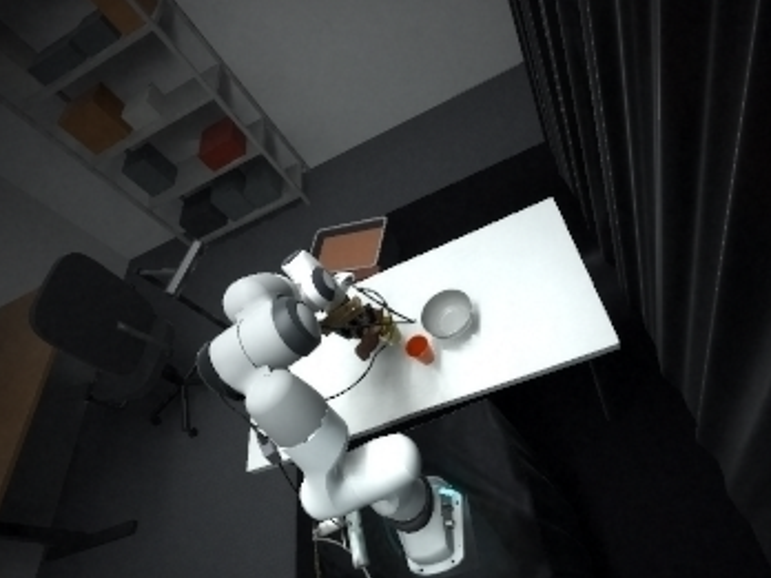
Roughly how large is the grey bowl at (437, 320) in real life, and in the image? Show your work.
Physical size ≈ 17.0 cm
Edges: (420, 314), (473, 314)
Apparent size = 473 − 420 = 53 px
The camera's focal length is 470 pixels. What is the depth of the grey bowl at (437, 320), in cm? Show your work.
Distance from the camera = focal length × physical size ÷ apparent size = 470 × 17.0 ÷ 53 = 150.8 cm
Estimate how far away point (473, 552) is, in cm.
109.6
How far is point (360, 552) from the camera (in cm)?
116.6
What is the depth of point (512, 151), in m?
2.91
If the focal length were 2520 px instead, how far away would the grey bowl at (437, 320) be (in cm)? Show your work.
Distance from the camera = focal length × physical size ÷ apparent size = 2520 × 17.0 ÷ 53 = 808.3 cm
